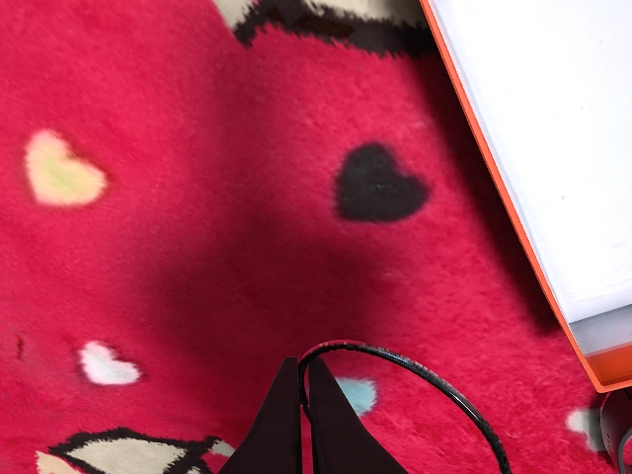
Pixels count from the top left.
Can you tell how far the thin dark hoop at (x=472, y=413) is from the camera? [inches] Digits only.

3.0

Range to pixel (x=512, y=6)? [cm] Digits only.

12.0

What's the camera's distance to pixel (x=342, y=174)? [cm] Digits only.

15.4

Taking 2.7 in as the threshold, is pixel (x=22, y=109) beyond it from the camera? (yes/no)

Yes.

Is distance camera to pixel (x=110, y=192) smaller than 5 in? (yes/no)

No.

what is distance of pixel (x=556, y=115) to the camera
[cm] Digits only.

13.2

